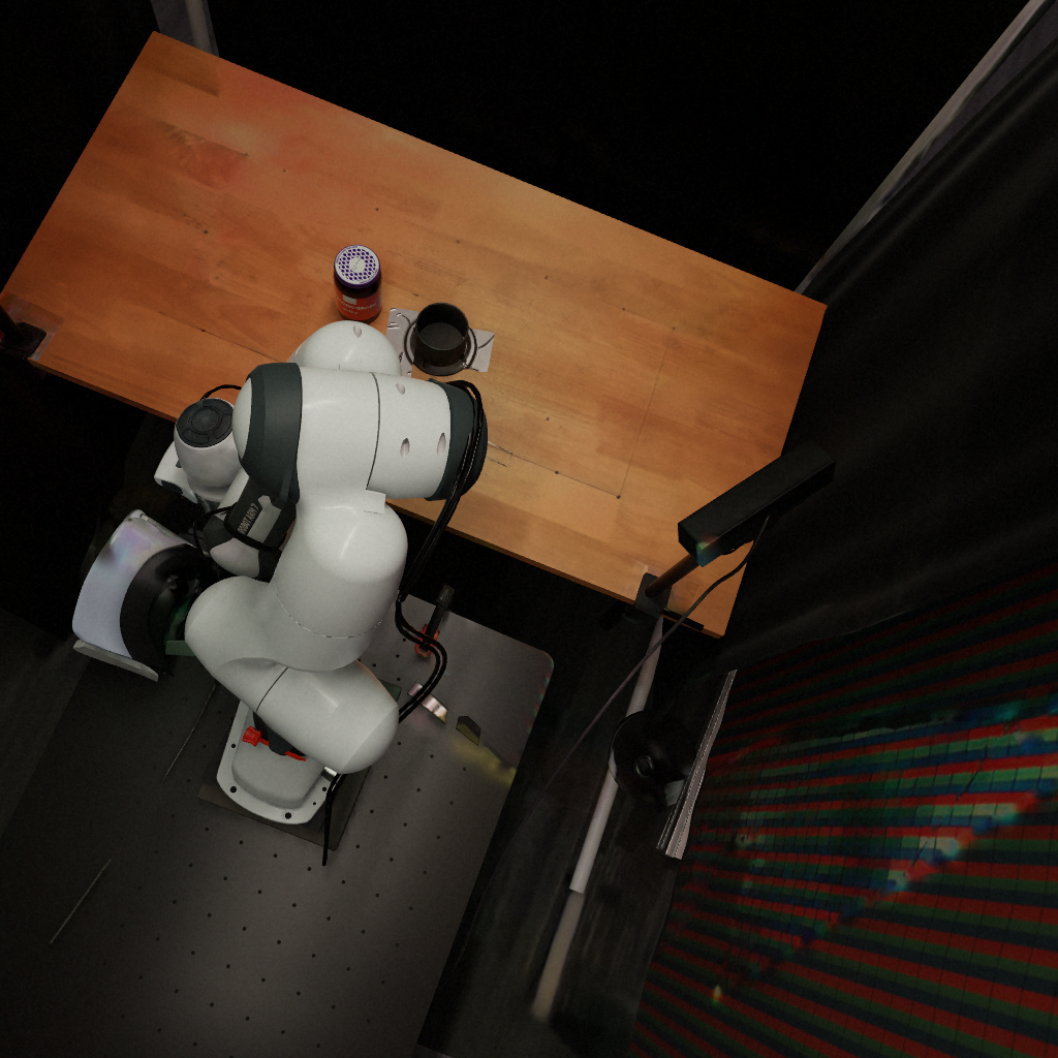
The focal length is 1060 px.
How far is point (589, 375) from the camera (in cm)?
167.3
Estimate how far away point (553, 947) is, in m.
2.27
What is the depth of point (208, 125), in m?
1.70
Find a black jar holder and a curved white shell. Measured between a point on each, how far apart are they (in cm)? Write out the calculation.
Black jar holder: at (419, 340), depth ~ 158.4 cm
Curved white shell: at (131, 601), depth ~ 134.1 cm
Gap across the image ~ 50.6 cm
Depth gap = 158.4 - 134.1 = 24.3 cm
Total distance = sqrt(gap across the image**2 + depth gap**2) = sqrt(50.6**2 + 24.3**2) = 56.1 cm
